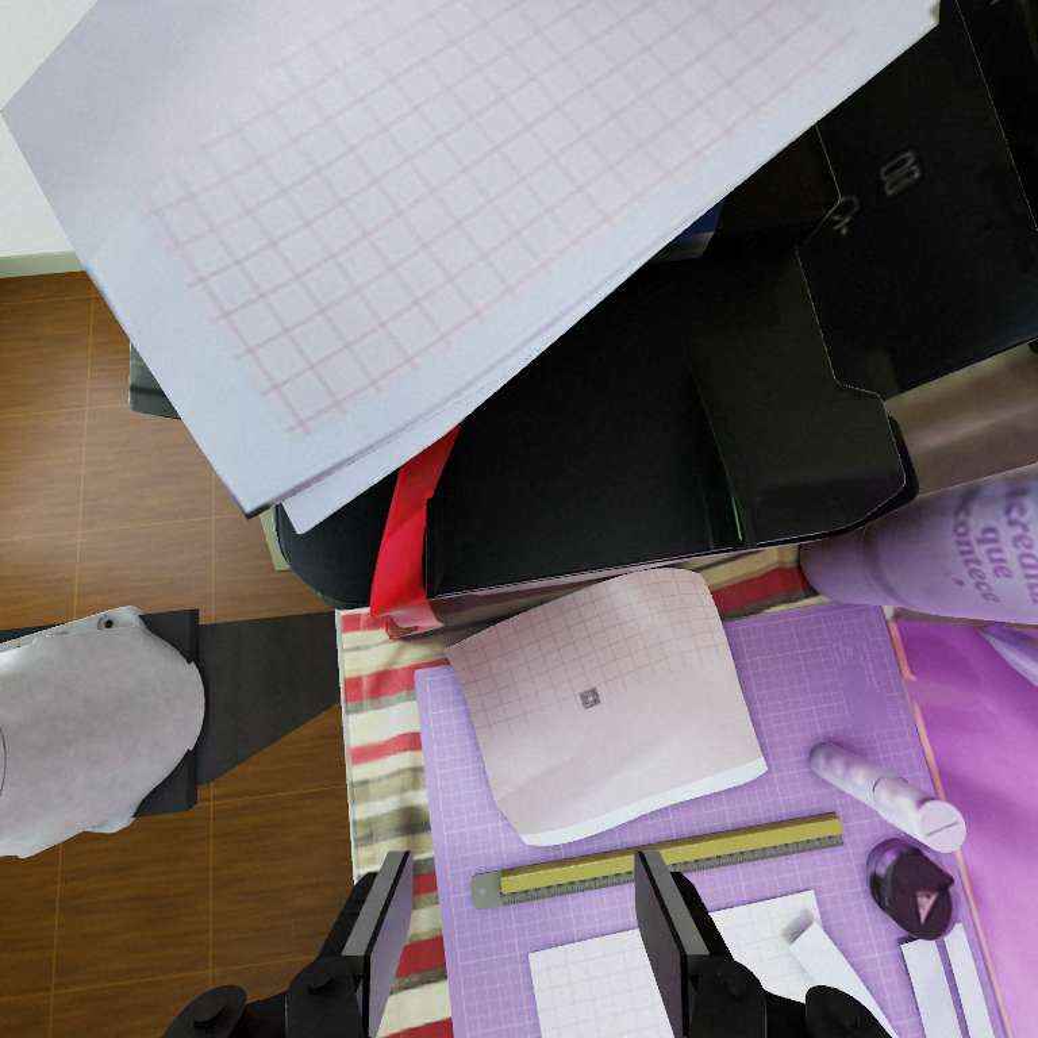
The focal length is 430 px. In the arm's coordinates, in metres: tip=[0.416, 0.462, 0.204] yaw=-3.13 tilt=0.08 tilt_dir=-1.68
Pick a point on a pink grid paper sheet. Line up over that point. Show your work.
Pink grid paper sheet: pixel (583, 758)
Where the gripper would land: (517, 692)
Gap right in the image ≈ 0.056 m
Gap up in the image ≈ -0.057 m
Image right, in the arm's axes = (cos(yaw), sin(yaw)) = (cos(-3.13), sin(-3.13)) = (-1.000, -0.012)
Image up, in the arm's axes = (-sin(yaw), cos(yaw)) = (0.012, -1.000)
Move = gap right · image right + gap up · image up = 0.056 · (-1.000, -0.012) + (-0.057) · (0.012, -1.000) = (-0.057, 0.056) m
New position = tip + move = (0.416, 0.462) + (-0.057, 0.056) = (0.359, 0.518) m
Length of the move = √((-0.057)² + 0.056²) = 0.080 m
Lined up already (within 0.02 m)? 0.080 ≥ 0.02, so no
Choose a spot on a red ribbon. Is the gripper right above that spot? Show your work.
Red ribbon: pixel (393, 577)
Where the gripper would land: (517, 692)
Gap right in the image ≈ -0.058 m
Gap up in the image ≈ 0.093 m
Image right, in the arm's axes = (cos(yaw), sin(yaw)) = (cos(-3.13), sin(-3.13)) = (-1.000, -0.012)
Image up, in the arm's axes = (-sin(yaw), cos(yaw)) = (0.012, -1.000)
Move = gap right · image right + gap up · image up = -0.058 · (-1.000, -0.012) + 0.093 · (0.012, -1.000) = (0.059, -0.092) m
New position = tip + move = (0.416, 0.462) + (0.059, -0.092) = (0.475, 0.370) m
Length of the move = √(0.059² + (-0.092)²) = 0.109 m
Lined up (within 0.02 m)? 0.109 ≥ 0.02, so no
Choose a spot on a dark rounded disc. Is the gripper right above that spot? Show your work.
Dark rounded disc: pixel (930, 887)
Where the gripper would land: (517, 692)
Gap right in the image ≈ 0.340 m
Gap up in the image ≈ -0.154 m
Image right, in the arm's axes = (cos(yaw), sin(yaw)) = (cos(-3.13), sin(-3.13)) = (-1.000, -0.012)
Image up, in the arm's axes = (-sin(yaw), cos(yaw)) = (0.012, -1.000)
Move = gap right · image right + gap up · image up = 0.340 · (-1.000, -0.012) + (-0.154) · (0.012, -1.000) = (-0.342, 0.150) m
New position = tip + move = (0.416, 0.462) + (-0.342, 0.150) = (0.074, 0.612) m
Length of the move = √((-0.342)² + 0.150²) = 0.373 m
Lined up (within 0.02 m)? 0.373 ≥ 0.02, so no
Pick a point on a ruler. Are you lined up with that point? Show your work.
Ruler: pixel (611, 862)
Where the gripper would land: (517, 692)
Gap right in the image ≈ 0.079 m
Gap up in the image ≈ -0.139 m
Image right, in the arm's axes = (cos(yaw), sin(yaw)) = (cos(-3.13), sin(-3.13)) = (-1.000, -0.012)
Image up, in the arm's axes = (-sin(yaw), cos(yaw)) = (0.012, -1.000)
Move = gap right · image right + gap up · image up = 0.079 · (-1.000, -0.012) + (-0.139) · (0.012, -1.000) = (-0.081, 0.138) m
New position = tip + move = (0.416, 0.462) + (-0.081, 0.138) = (0.335, 0.600) m
Length of the move = √((-0.081)² + 0.138²) = 0.160 m
Lined up (within 0.02 m)? 0.160 ≥ 0.02, so no
